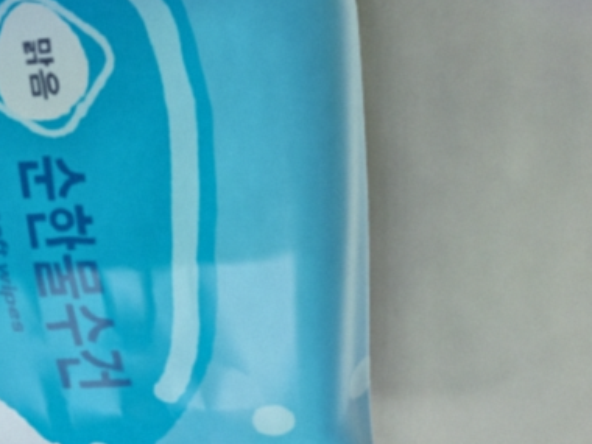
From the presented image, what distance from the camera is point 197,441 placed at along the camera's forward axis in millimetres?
152

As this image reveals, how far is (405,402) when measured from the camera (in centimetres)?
20.0

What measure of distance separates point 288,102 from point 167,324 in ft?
0.126

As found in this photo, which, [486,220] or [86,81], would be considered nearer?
[86,81]

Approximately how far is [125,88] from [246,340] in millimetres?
41

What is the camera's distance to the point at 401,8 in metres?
0.177

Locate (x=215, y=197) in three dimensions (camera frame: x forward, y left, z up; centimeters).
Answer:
(13.8, 1.2, 0.4)

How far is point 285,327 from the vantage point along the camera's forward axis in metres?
0.145

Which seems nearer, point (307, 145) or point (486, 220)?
point (307, 145)

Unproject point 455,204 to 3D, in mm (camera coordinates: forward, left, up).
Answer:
(186, -32, 3)

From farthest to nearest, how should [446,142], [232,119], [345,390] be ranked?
[446,142] > [345,390] > [232,119]

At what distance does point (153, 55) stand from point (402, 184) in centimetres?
6.8

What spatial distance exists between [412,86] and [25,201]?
7.7 cm

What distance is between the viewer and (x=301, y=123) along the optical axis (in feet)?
0.453

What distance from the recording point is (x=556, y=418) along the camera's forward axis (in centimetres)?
19.6

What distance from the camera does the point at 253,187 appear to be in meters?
0.138

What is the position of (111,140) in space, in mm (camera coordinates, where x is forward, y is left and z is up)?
(138, 26, 12)

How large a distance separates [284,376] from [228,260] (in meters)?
0.021

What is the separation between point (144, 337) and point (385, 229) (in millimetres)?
62

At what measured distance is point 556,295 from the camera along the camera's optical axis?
18.9 cm

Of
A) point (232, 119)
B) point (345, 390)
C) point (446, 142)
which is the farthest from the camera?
point (446, 142)

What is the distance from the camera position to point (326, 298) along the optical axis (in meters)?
0.147

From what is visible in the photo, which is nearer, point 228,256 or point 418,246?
point 228,256
